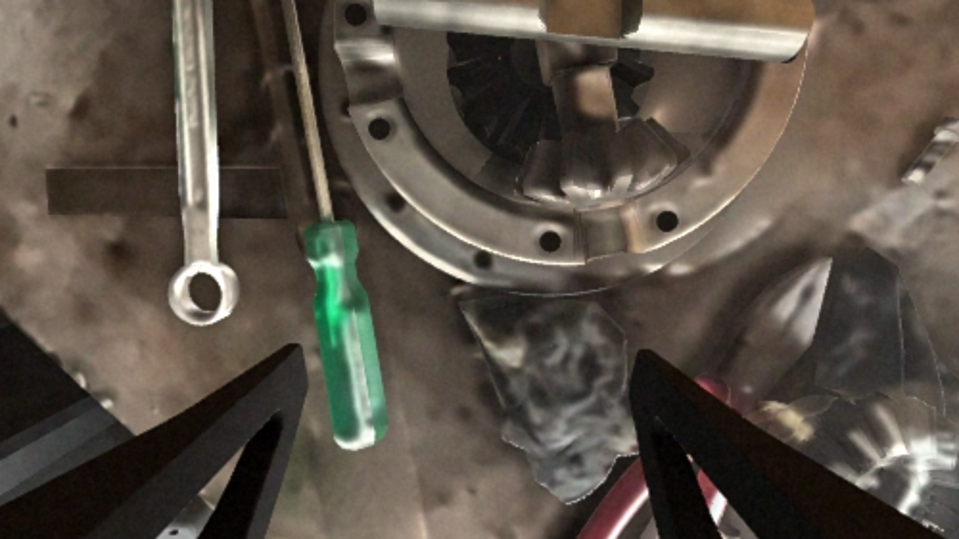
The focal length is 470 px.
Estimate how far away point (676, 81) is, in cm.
20.6
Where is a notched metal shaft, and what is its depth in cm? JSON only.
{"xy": [754, 33], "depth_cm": 13.8}
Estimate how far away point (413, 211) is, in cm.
22.1
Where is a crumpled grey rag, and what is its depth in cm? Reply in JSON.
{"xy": [537, 371], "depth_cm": 22.5}
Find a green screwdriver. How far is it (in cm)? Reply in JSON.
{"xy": [351, 371], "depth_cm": 21.9}
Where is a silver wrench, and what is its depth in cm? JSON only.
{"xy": [198, 179], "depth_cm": 23.1}
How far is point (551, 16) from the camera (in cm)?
14.5
